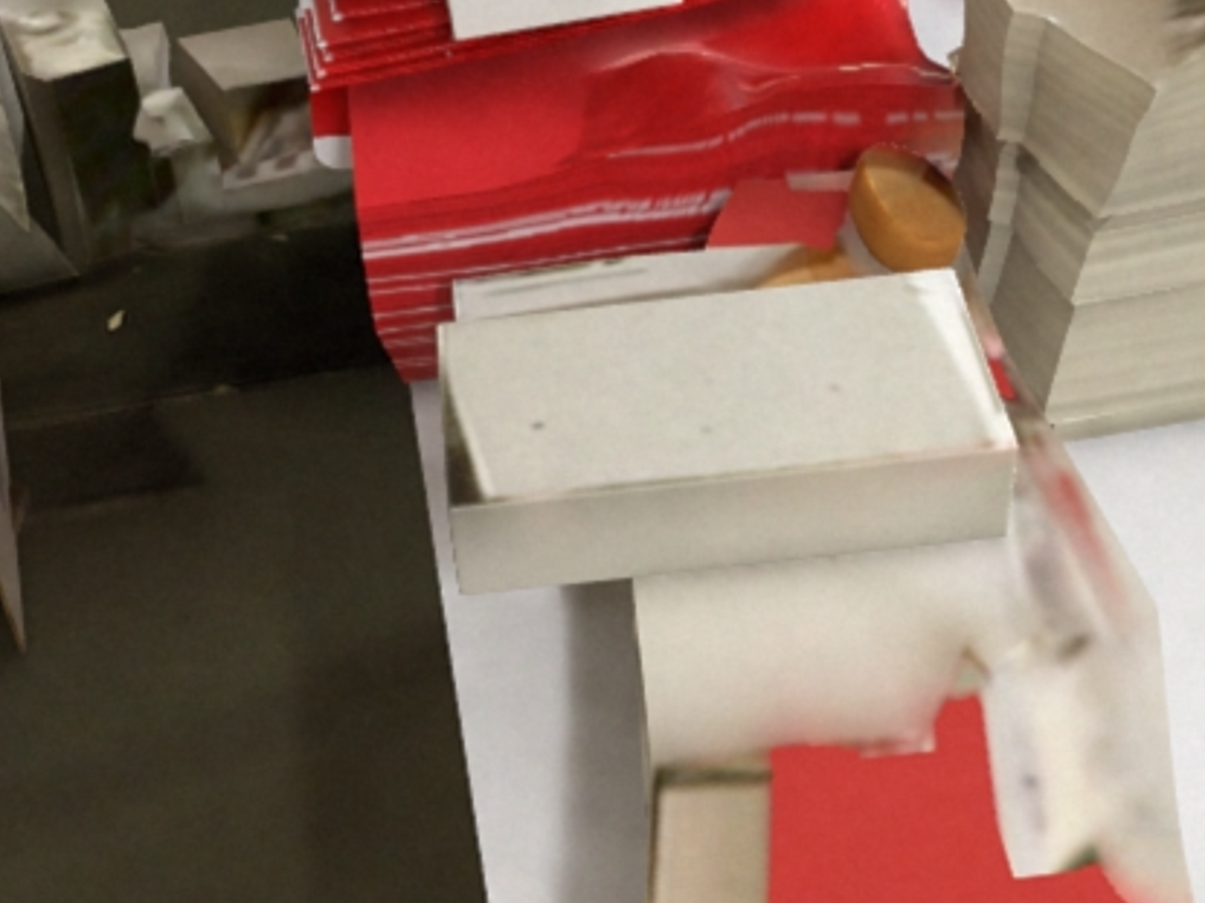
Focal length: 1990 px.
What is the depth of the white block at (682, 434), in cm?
81.4
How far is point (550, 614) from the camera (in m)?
0.969
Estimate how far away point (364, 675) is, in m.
2.064
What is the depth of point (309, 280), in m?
2.559
